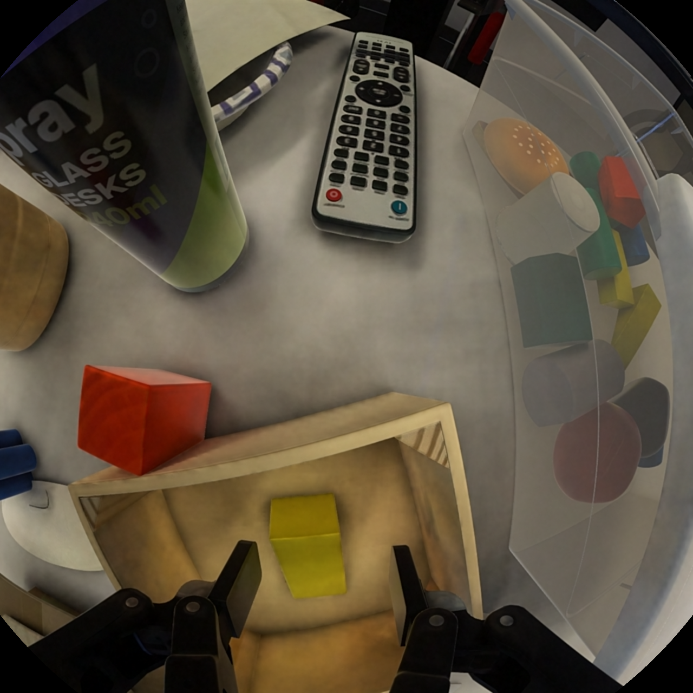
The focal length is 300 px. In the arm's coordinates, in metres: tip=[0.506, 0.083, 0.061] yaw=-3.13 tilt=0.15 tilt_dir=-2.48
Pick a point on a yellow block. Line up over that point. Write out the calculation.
Yellow block: pixel (305, 547)
Going straight down, the gripper lands at: (323, 549)
Error right in the image ≈ -0.007 m
Error up in the image ≈ 0.001 m
Image right, in the arm's axes = (cos(yaw), sin(yaw)) = (cos(-3.13), sin(-3.13)) = (-1.000, -0.012)
Image up, in the arm's axes = (-sin(yaw), cos(yaw)) = (0.012, -1.000)
Move = error right × image right + error up × image up = -0.007 × (-1.000, -0.012) + 0.001 × (0.012, -1.000) = (0.007, -0.001) m
Goal = tip + move = (0.506, 0.083) + (0.007, -0.001) = (0.513, 0.082) m
Distance to move = √(0.007² + (-0.001)²) = 0.007 m
Lined up before the move (within 0.02 m)? 0.007 < 0.02, so yes
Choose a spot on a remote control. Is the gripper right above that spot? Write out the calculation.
Remote control: pixel (358, 189)
Going straight down, the gripper lands at: (323, 549)
Error right in the image ≈ 0.016 m
Error up in the image ≈ 0.162 m
Image right, in the arm's axes = (cos(yaw), sin(yaw)) = (cos(-3.13), sin(-3.13)) = (-1.000, -0.012)
Image up, in the arm's axes = (-sin(yaw), cos(yaw)) = (0.012, -1.000)
Move = error right × image right + error up × image up = 0.016 × (-1.000, -0.012) + 0.162 × (0.012, -1.000) = (-0.014, -0.162) m
Goal = tip + move = (0.506, 0.083) + (-0.014, -0.162) = (0.492, -0.079) m
Distance to move = √((-0.014)² + (-0.162)²) = 0.163 m
Lined up (within 0.02 m)? 0.163 ≥ 0.02, so no
